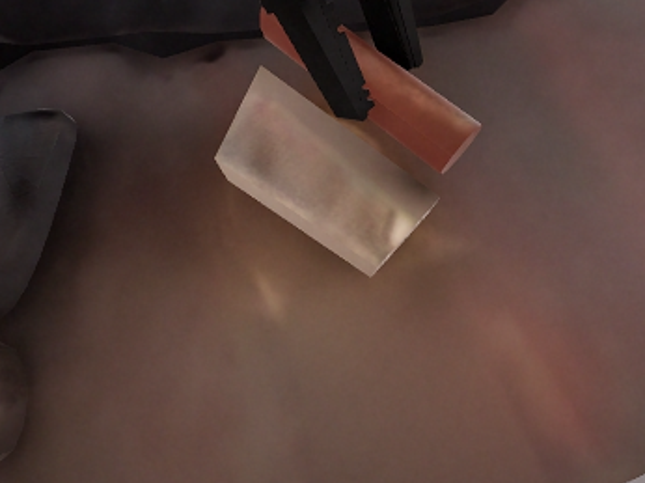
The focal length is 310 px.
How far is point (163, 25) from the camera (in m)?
0.162
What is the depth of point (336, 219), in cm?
11.2
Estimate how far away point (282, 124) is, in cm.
12.3
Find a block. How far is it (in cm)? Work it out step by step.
Position in the image: (291, 144)
Edges: (234, 115), (404, 239)
Span in the image = √((404 - 234)² + (239 - 115)²) = 210 px
True span ≈ 8.4 cm
Distance from the camera = focal length · true span / span in the image = 310 · 8.4 / 210 = 12.4 cm
